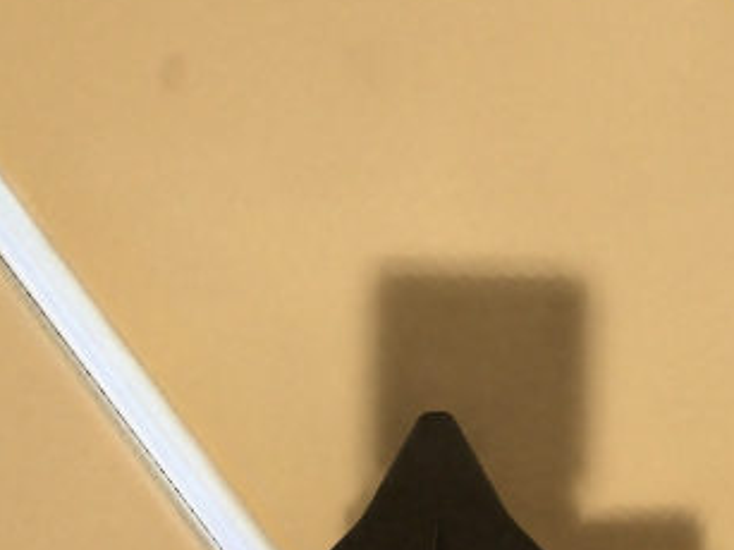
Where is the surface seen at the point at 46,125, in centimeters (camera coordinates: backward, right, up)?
(-15.1, -5.4, 2.5)

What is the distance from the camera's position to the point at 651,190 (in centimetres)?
16.3

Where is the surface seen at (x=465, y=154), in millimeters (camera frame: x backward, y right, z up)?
(-159, 20, 23)

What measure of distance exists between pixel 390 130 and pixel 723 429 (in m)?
0.094

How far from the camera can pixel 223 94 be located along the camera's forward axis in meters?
0.154

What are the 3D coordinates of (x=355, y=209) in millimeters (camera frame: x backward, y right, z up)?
(-155, -1, 12)

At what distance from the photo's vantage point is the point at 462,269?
15.7cm

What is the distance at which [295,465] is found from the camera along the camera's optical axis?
15.0 cm

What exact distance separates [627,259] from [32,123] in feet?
0.374

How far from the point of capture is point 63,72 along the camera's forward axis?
0.498 feet

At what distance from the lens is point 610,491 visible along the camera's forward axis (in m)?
0.157

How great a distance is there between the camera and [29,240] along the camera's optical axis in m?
0.150

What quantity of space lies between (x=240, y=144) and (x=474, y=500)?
0.094 m

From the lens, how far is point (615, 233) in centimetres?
16.1

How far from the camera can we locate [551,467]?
156 mm

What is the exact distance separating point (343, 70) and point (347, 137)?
1.3cm

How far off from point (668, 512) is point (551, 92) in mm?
91
